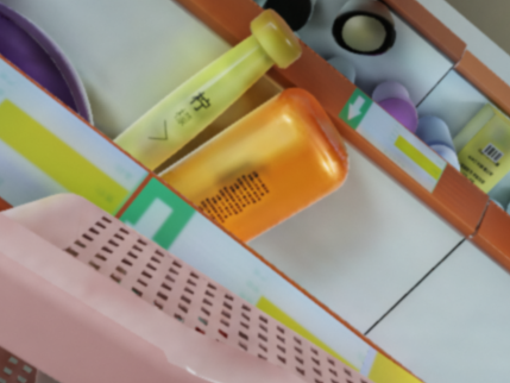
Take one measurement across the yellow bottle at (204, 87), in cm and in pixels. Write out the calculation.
Actual size ≈ 3.3 cm
Endpoints: (194, 75), (223, 110)
Size in the image = √((223 − 194)² + (110 − 75)²) = 45 px
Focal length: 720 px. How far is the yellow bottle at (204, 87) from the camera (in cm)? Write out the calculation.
Distance = focal length × actual size / size in the image = 720 × 3.3 / 45 = 52.8 cm
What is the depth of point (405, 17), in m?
1.00
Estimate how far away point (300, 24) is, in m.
0.91
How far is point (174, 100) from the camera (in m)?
0.51
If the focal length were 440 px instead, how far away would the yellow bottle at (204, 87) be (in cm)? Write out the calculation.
Distance = focal length × actual size / size in the image = 440 × 3.3 / 45 = 32.3 cm
